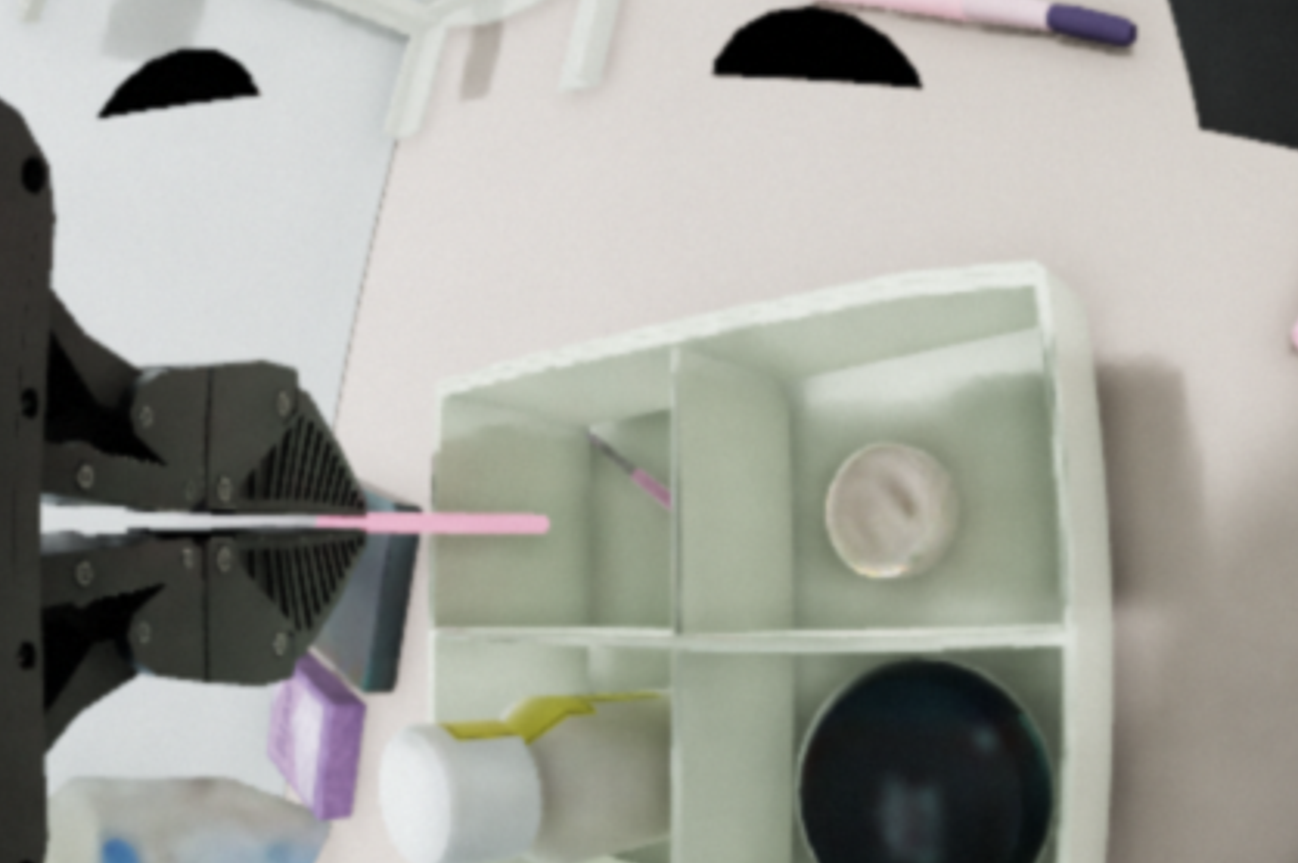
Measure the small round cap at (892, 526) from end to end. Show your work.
True size ≈ 3.1 cm
Endpoints: (892, 443), (892, 577)
Size in pixels = 577 - 443 = 134 px
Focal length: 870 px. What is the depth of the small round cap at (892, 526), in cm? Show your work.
Distance = focal length · true size / size in pixels = 870 · 3.1 / 134 = 20.1 cm
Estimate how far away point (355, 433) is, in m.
0.43
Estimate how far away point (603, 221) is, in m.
0.31
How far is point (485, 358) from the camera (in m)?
0.35
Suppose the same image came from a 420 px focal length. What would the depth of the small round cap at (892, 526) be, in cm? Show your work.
Distance = focal length · true size / size in pixels = 420 · 3.1 / 134 = 9.7 cm
